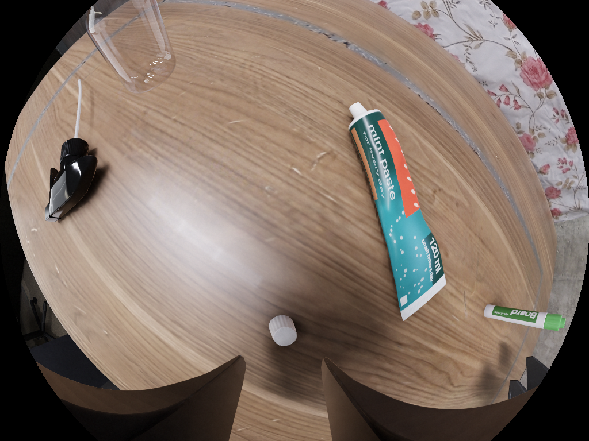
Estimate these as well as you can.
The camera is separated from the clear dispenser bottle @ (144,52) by 9.1 cm.
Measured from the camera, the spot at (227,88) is 14.8 cm away.
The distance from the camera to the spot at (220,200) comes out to 13.6 cm.
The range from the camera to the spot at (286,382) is 12.4 cm.
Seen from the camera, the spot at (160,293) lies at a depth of 12.0 cm.
